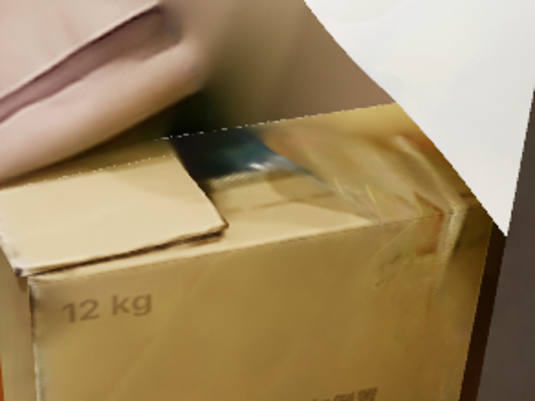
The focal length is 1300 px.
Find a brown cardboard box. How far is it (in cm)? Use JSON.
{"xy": [250, 352], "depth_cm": 74.4}
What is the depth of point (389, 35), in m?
0.641
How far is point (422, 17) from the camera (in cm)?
62.9
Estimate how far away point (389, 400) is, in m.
0.801
